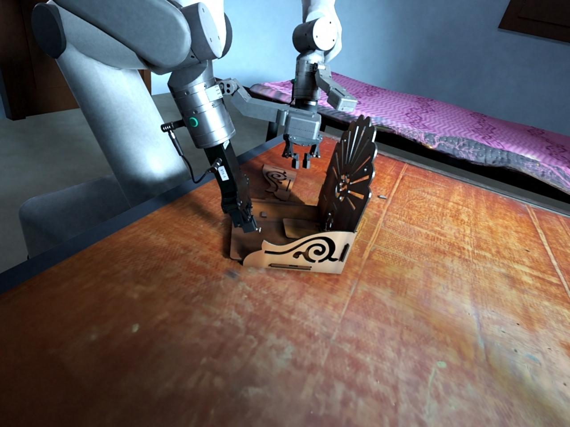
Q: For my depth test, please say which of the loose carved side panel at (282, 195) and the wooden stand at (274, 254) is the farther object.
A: The loose carved side panel.
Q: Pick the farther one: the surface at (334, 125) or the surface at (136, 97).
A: The surface at (334, 125).
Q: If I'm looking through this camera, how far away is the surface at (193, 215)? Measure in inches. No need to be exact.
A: About 23 in.
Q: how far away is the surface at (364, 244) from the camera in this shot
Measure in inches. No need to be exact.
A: About 24 in.
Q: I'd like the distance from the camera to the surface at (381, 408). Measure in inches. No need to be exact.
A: About 14 in.
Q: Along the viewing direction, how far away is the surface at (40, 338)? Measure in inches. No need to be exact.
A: About 14 in.
